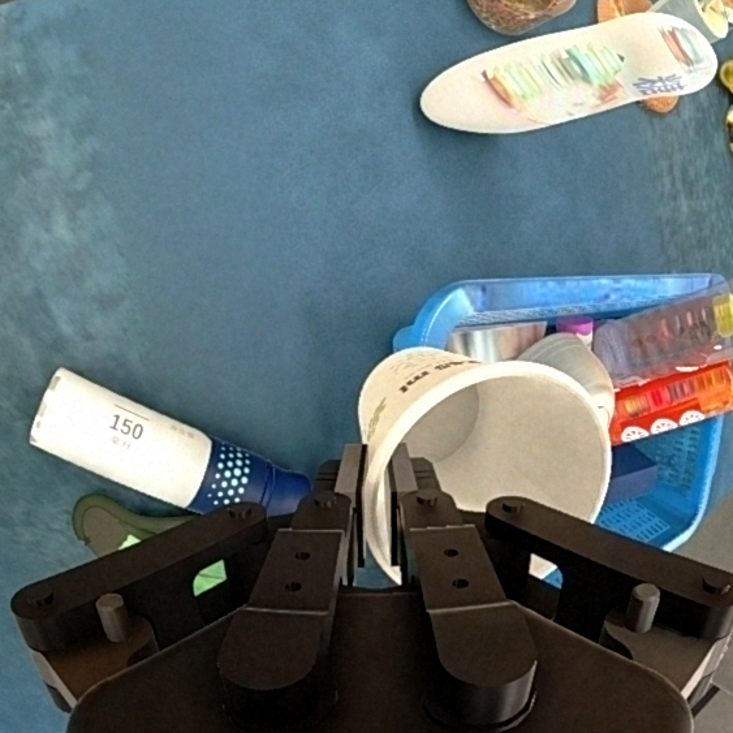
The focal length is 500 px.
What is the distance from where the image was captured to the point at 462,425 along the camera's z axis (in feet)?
0.72

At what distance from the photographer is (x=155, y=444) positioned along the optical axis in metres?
0.26

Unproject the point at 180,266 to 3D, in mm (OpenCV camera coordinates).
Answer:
(-116, -61, 293)

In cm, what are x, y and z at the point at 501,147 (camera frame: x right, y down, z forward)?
(11.2, -17.8, 37.4)

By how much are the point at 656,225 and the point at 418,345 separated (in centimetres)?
39.7

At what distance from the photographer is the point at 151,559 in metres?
0.09

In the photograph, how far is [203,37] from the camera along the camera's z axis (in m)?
0.27

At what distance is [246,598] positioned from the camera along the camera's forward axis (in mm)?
104

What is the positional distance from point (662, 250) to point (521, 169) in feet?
0.75

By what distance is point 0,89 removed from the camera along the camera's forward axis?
0.22m

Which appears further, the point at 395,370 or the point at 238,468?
the point at 238,468

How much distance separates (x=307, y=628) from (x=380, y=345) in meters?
0.31

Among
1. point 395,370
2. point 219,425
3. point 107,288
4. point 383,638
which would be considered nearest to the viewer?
point 383,638

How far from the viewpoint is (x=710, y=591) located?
0.06 meters

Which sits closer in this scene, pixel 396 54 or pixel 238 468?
pixel 238 468

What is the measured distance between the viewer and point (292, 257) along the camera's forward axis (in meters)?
0.32

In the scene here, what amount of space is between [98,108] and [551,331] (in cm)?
39.4
